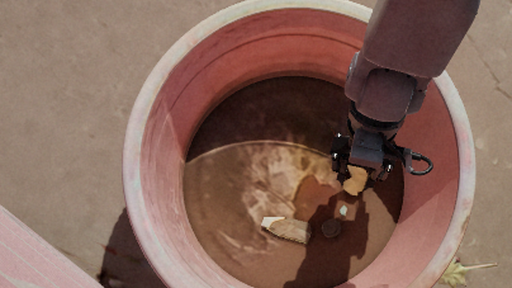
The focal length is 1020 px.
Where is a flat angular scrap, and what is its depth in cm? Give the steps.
Pixel: (284, 225)
Opposite edges: (262, 221), (310, 234)
Size in the image = √((310 − 262)² + (234 − 221)²) = 50 px
Actual size ≈ 7.3 cm
Distance = focal length × actual size / size in the image = 1020 × 7.3 / 50 = 148.9 cm
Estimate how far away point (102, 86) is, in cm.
155.6
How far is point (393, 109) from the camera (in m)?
1.23
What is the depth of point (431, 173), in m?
1.46
